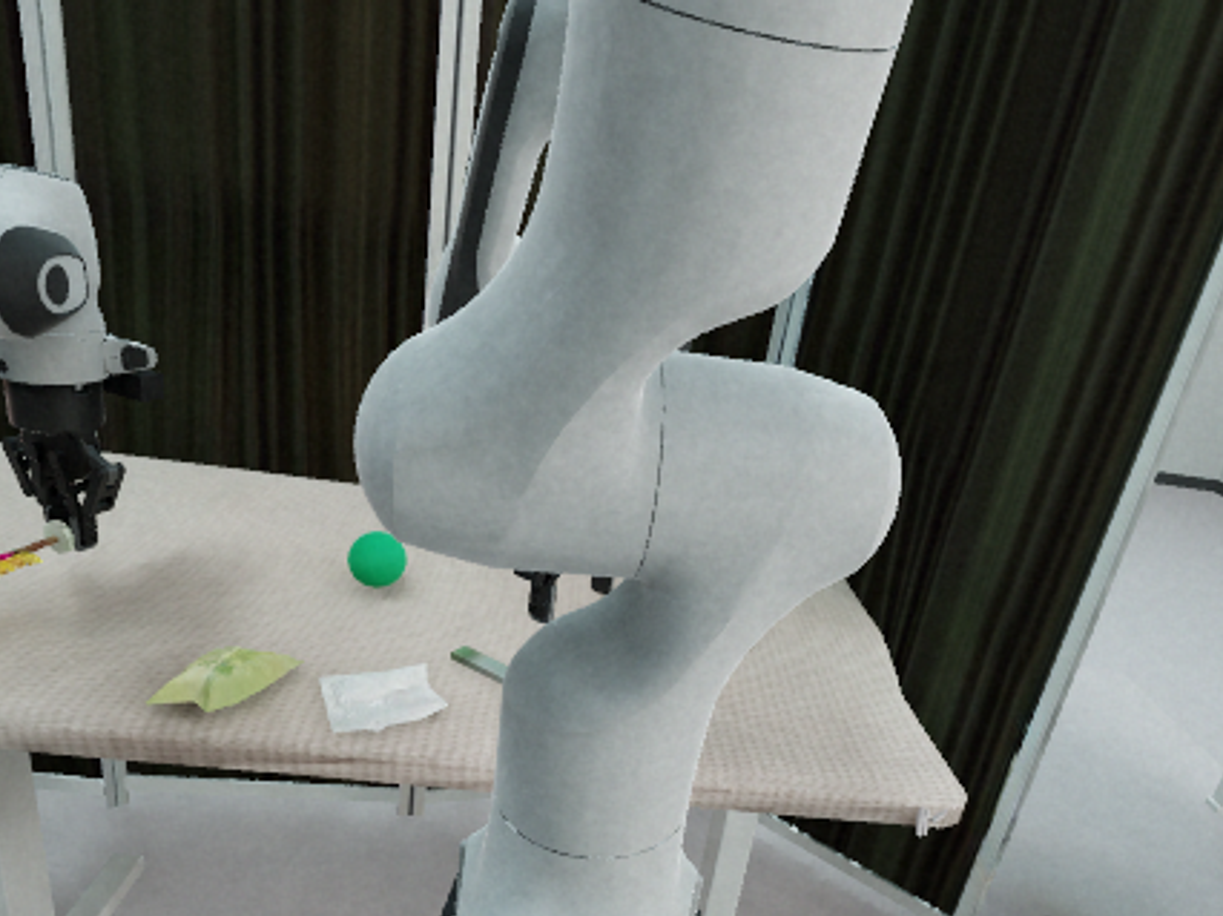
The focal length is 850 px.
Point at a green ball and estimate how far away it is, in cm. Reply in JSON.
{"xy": [377, 569], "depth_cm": 94.8}
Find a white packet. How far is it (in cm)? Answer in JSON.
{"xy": [354, 696], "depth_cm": 76.4}
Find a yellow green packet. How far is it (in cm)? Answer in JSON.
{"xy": [211, 690], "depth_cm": 72.1}
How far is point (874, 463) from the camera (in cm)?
38.4
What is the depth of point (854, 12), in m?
0.246
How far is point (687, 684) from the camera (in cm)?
40.1
